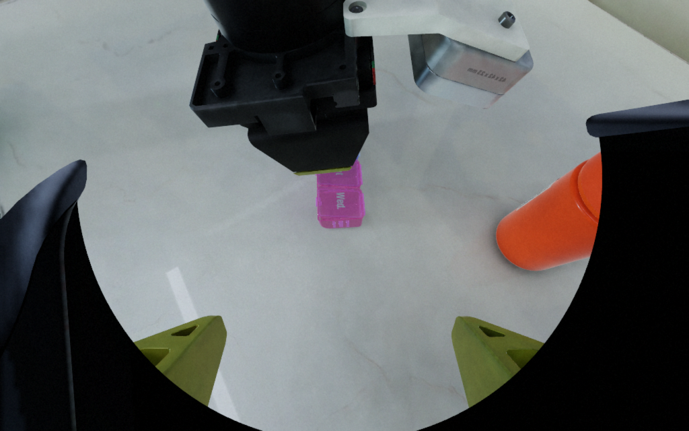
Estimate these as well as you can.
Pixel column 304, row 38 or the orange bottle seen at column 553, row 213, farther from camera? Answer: Comparing the orange bottle seen at column 553, row 213 and pixel column 304, row 38, the more distant object is the orange bottle seen at column 553, row 213.
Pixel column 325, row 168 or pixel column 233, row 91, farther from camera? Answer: Comparing pixel column 233, row 91 and pixel column 325, row 168, the more distant object is pixel column 325, row 168.
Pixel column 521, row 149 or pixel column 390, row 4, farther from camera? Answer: Comparing pixel column 390, row 4 and pixel column 521, row 149, the more distant object is pixel column 521, row 149.
